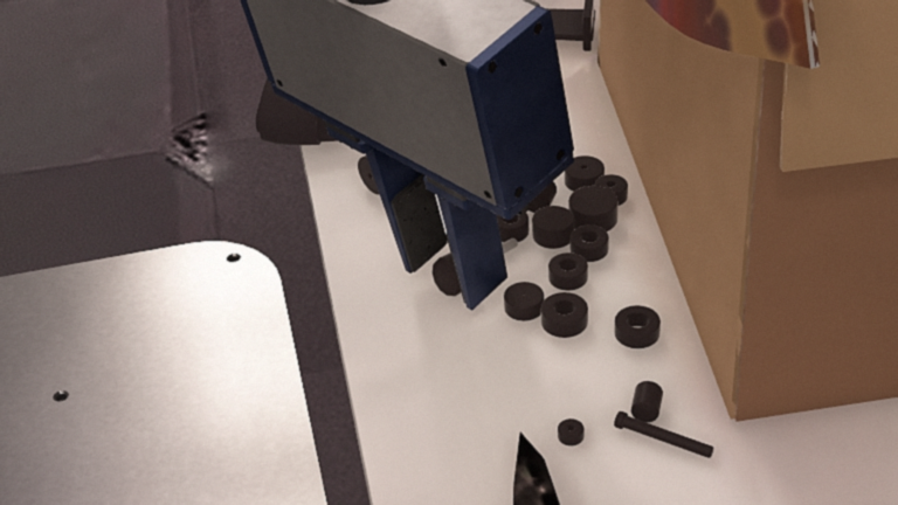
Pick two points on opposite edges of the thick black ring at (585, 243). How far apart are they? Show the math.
Real size ≈ 2.0 cm
Opposite edges: (569, 243), (609, 243)
Size in the image = 609 - 569 = 40 px
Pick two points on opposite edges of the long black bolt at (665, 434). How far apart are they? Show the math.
Real size ≈ 4.6 cm
Opposite edges: (615, 418), (713, 450)
Size in the image = √((713 - 615)² + (450 - 418)²) = 103 px
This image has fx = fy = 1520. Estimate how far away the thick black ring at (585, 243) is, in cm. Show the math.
Depth = focal length × real size / size in the image = 1520 × 2.0 / 40 = 76.0 cm
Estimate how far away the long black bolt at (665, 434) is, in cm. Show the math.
Depth = focal length × real size / size in the image = 1520 × 4.6 / 103 = 67.9 cm
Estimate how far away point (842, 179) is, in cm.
61.0
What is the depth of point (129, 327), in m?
1.287
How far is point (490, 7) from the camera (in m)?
0.600
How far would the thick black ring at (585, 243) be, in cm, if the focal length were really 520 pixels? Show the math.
Depth = focal length × real size / size in the image = 520 × 2.0 / 40 = 26.0 cm
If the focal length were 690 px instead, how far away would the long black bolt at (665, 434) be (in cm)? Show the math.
Depth = focal length × real size / size in the image = 690 × 4.6 / 103 = 30.8 cm
